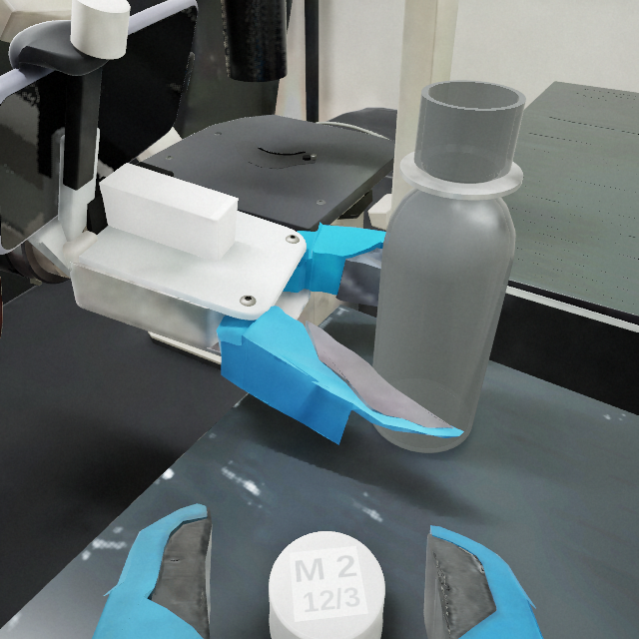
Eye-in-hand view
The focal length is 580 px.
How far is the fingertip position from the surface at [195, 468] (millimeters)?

92mm

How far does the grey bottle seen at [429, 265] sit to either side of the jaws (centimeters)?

4.0cm right

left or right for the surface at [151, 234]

left

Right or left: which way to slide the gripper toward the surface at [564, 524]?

right

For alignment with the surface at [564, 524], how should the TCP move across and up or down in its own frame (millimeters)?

103mm right, 17mm down

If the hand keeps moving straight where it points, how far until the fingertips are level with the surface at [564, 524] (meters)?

0.048m

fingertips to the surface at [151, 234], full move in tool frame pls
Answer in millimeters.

82mm left, 105mm up, 100mm forward

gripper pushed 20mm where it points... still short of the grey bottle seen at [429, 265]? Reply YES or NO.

YES

